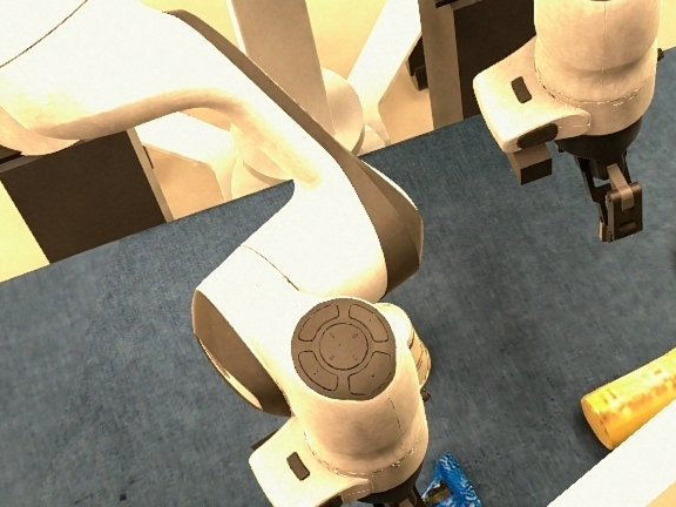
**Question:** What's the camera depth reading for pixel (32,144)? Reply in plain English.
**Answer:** It's roughly 1.71 m from the lens.

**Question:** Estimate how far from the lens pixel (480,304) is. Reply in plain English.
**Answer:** It's 1.59 m away.

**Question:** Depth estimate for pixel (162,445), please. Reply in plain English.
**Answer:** It's 1.56 m away.

